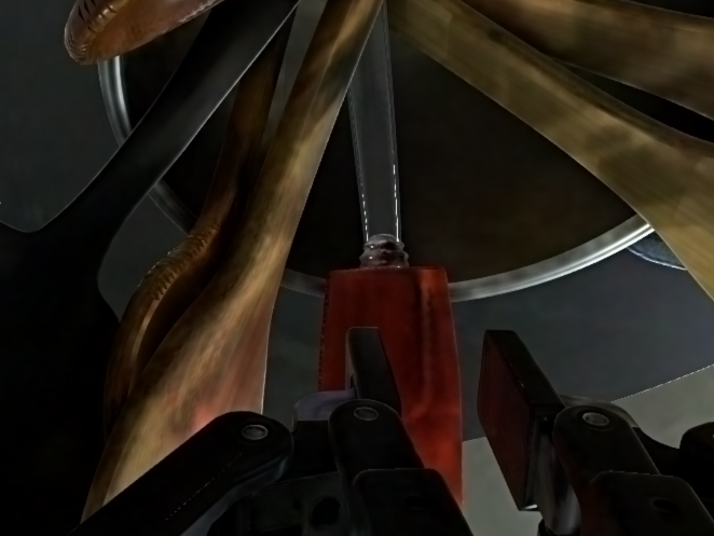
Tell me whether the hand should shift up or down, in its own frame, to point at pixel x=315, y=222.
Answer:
Up
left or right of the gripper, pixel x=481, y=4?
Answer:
Right
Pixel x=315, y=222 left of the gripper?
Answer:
Yes
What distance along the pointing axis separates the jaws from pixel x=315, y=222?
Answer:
6.6 cm
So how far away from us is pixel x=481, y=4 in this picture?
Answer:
20.4 cm
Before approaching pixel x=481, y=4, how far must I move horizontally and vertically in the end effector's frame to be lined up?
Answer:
Right 2.0 cm / up 7.8 cm
